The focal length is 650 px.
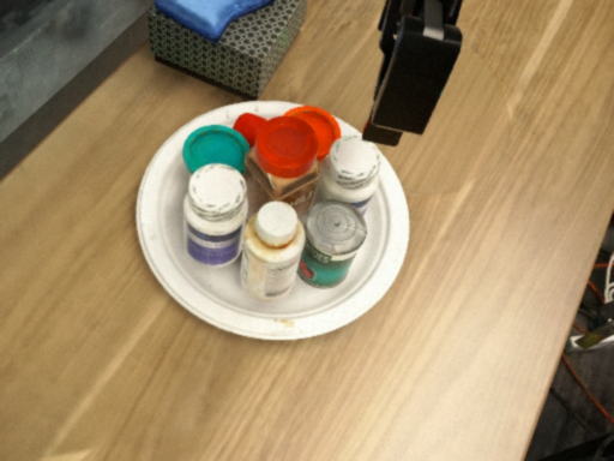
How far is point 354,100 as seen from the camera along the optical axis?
0.609 meters

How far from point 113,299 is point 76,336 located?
0.037m

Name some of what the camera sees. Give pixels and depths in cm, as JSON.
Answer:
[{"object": "green can", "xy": [341, 226], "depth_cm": 46.3}, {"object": "white bottle", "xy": [203, 237], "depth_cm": 45.8}, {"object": "patterned box", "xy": [247, 47], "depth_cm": 54.1}]

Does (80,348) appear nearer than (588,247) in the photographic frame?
Yes

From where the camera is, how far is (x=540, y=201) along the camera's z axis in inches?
22.99

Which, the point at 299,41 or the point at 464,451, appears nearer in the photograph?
the point at 464,451

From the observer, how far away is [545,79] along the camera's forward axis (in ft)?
2.165

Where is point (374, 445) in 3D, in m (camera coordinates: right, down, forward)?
(0.048, 0.152, 0.457)

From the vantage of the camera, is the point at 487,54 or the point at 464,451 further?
the point at 487,54

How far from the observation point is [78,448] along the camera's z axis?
1.405ft

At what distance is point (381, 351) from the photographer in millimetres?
493

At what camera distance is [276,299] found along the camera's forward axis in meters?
0.492

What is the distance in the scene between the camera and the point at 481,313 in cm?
52.0

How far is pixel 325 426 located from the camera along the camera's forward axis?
1.505 ft

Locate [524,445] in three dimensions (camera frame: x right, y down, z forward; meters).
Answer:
(0.159, 0.157, 0.473)

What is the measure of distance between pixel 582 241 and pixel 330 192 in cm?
24.4

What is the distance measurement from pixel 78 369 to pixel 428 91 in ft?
1.016

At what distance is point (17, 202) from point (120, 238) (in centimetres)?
8.6
